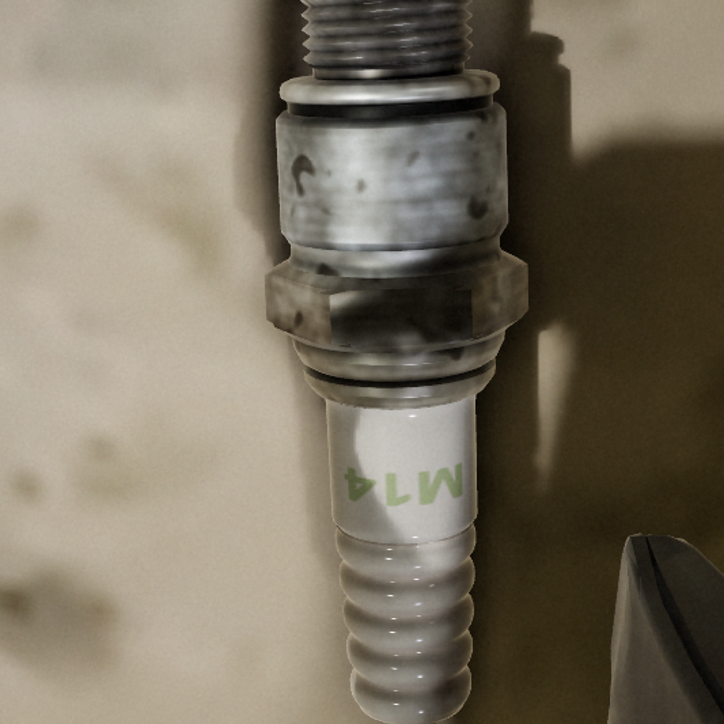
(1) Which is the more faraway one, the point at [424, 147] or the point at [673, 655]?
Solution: point at [424, 147]
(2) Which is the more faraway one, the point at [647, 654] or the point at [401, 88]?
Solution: point at [401, 88]
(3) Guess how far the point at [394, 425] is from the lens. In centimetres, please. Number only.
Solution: 13.3
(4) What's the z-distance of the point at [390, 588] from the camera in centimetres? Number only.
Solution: 13.8
